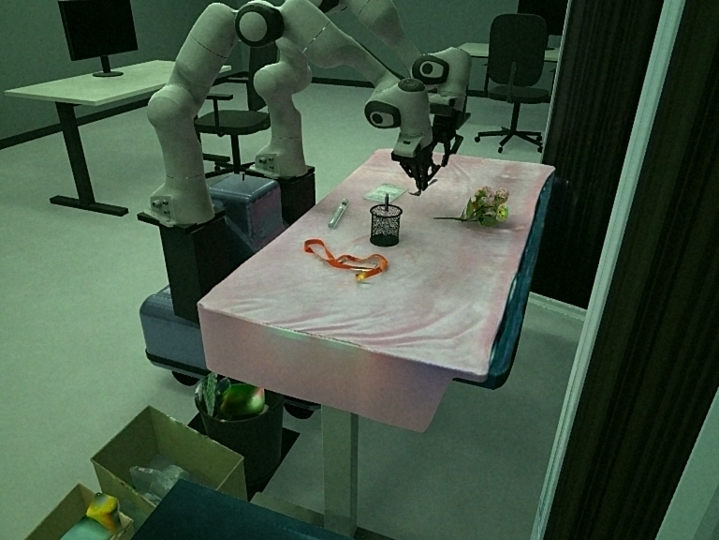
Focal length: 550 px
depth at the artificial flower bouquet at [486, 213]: 1.66 metres.
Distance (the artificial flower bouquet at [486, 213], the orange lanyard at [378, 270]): 0.47 metres.
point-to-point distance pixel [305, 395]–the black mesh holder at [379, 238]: 0.50 metres.
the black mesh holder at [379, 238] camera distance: 1.54 metres.
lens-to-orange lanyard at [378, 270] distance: 1.39 metres.
